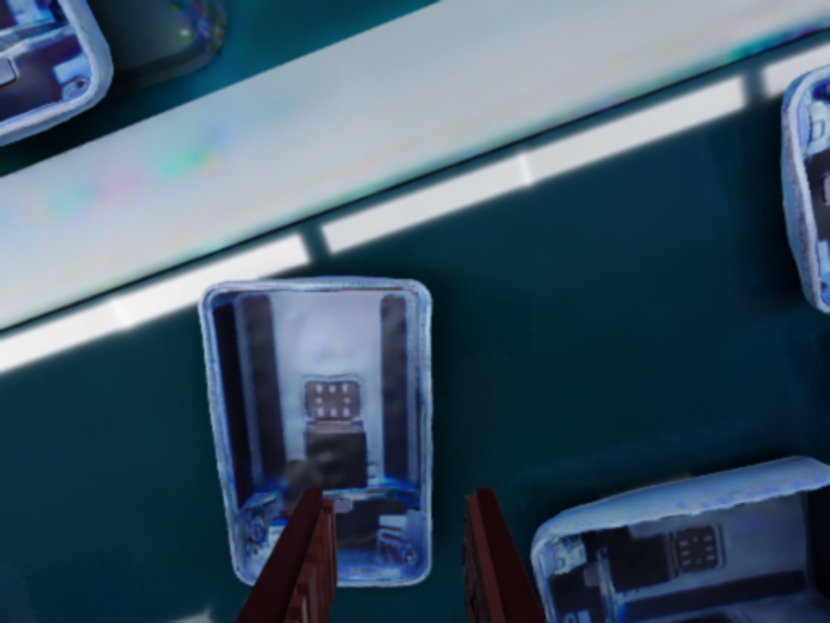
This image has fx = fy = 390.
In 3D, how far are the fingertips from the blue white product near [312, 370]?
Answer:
approx. 2.3 inches
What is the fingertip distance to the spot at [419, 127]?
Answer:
approx. 4.0 inches
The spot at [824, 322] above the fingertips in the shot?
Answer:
yes
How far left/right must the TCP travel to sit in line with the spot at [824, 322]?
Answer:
5.3 inches right
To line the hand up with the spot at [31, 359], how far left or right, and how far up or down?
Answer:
4.9 inches left, then 0.9 inches up
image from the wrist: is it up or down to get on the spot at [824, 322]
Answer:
up
